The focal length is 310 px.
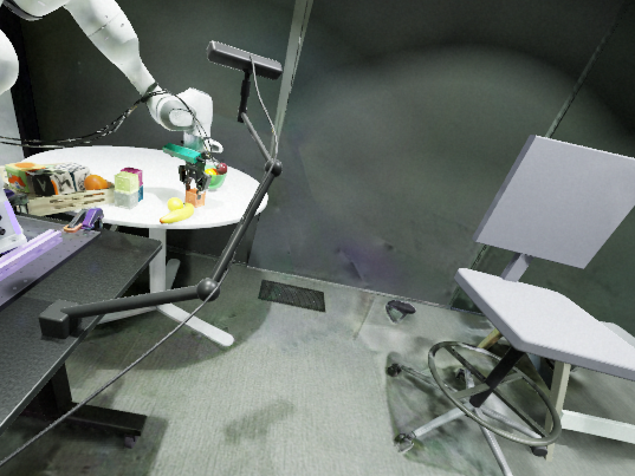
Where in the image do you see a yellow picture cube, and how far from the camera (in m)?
[18, 178], 0.876 m

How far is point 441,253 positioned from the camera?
230.2 centimetres

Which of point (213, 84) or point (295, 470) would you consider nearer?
point (295, 470)

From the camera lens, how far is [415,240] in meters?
2.245

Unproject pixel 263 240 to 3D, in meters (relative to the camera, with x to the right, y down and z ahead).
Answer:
(-0.400, 0.028, 2.157)

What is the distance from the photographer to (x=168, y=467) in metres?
0.944

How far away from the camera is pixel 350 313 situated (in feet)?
6.855

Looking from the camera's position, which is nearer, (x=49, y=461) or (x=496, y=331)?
(x=49, y=461)

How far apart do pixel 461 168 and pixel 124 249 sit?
1.929m

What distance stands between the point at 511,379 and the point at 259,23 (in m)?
2.088

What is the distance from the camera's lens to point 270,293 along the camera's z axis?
2.038 meters

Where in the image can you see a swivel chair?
[578,208]

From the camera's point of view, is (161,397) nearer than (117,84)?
Yes

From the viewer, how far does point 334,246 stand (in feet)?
7.274

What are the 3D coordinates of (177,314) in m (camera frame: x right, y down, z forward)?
(-0.767, 0.421, 1.580)

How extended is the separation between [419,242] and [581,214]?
101.6 cm

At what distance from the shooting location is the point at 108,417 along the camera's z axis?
92.7cm

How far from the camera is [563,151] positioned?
120.5 cm

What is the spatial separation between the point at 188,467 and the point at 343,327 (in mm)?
1156
